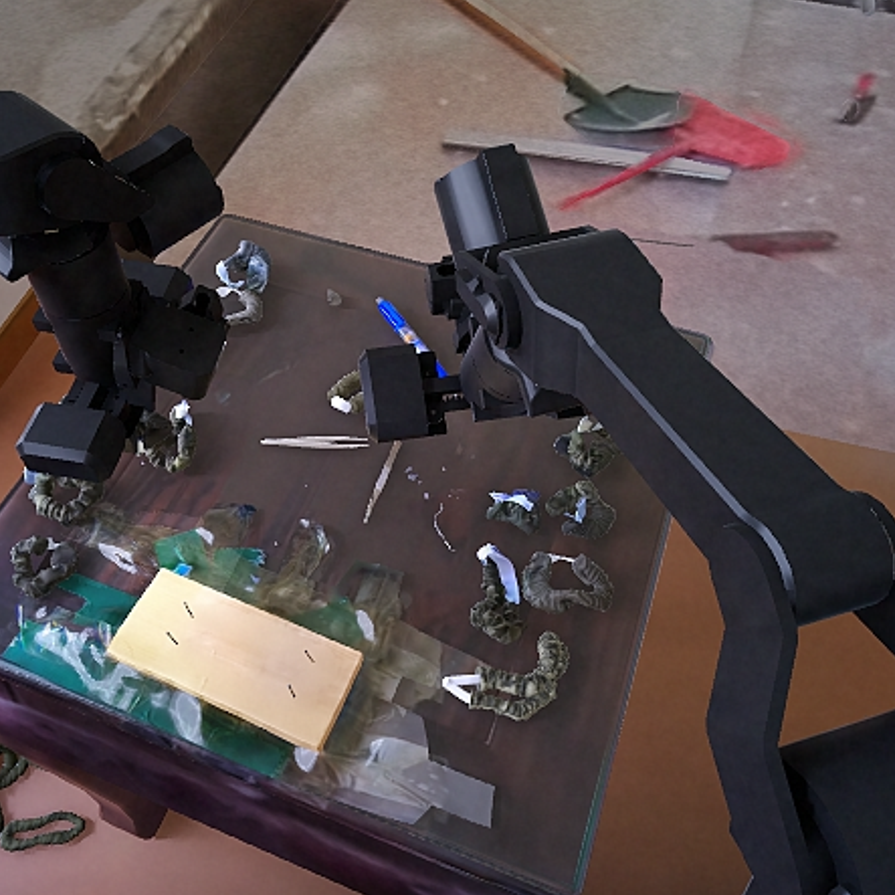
- the beige nail board width estimate: 82 millimetres
- the beige nail board depth estimate: 687 millimetres
- the olive scrunchie at [550, 667] camera distance: 674 millimetres
